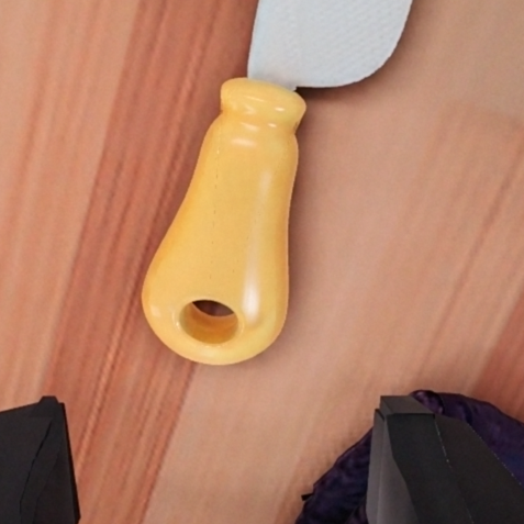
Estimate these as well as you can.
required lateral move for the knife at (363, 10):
Right.
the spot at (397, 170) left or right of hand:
Right.
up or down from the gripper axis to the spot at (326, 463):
Down.
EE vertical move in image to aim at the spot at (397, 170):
Up.
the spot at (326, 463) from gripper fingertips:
6.5 cm.
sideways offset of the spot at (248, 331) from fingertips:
0.4 cm to the right.
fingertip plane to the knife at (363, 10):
4.4 cm.
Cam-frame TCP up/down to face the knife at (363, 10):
Up.
